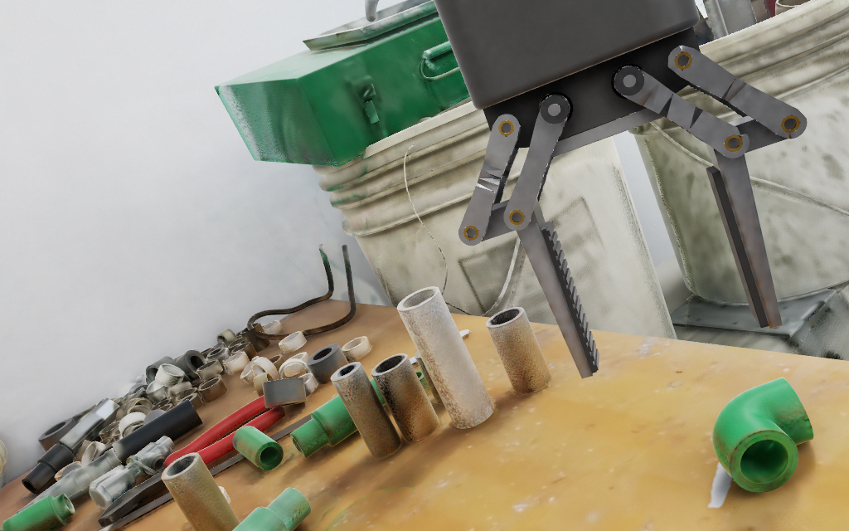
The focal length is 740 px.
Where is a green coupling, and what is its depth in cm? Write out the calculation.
Pixel: (322, 422)
Opposite edges: (311, 412), (334, 446)
Size in the image = √((334 - 311)² + (446 - 412)²) = 41 px
Physical size ≈ 2.8 cm
Depth = focal length × physical size / size in the image = 740 × 2.8 / 41 = 50.5 cm
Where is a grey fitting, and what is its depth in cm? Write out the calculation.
Pixel: (275, 392)
Opposite edges: (263, 395), (304, 389)
Size in the image = √((304 - 263)² + (395 - 389)²) = 41 px
Physical size ≈ 3.3 cm
Depth = focal length × physical size / size in the image = 740 × 3.3 / 41 = 59.6 cm
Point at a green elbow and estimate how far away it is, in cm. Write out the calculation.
Pixel: (742, 439)
Opposite edges: (718, 460), (808, 416)
Size in the image = √((808 - 718)² + (460 - 416)²) = 100 px
Physical size ≈ 4.0 cm
Depth = focal length × physical size / size in the image = 740 × 4.0 / 100 = 29.6 cm
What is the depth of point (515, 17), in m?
0.269
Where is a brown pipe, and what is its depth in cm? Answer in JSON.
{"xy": [194, 479], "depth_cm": 43.8}
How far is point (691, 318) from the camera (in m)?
0.913
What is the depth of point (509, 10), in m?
0.269
